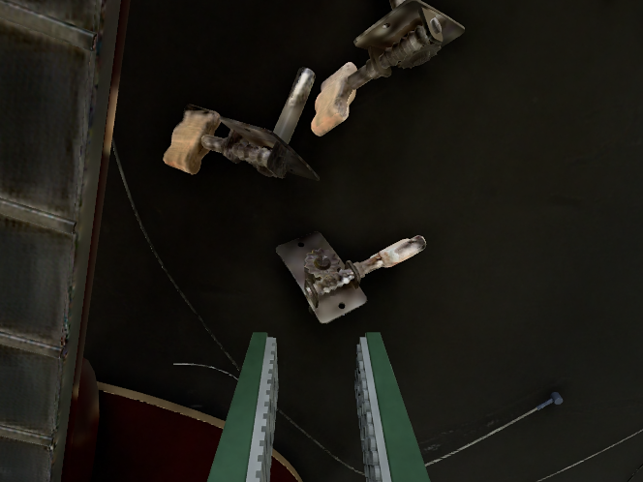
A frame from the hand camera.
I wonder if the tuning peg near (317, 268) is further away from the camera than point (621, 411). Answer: Nope.
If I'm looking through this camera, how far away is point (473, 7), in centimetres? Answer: 14.1 cm.
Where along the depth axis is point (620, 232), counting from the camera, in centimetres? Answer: 17.6 cm.
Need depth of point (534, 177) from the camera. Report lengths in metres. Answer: 0.165 m.
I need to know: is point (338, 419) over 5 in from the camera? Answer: Yep.
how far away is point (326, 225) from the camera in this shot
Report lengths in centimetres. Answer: 17.1 cm.
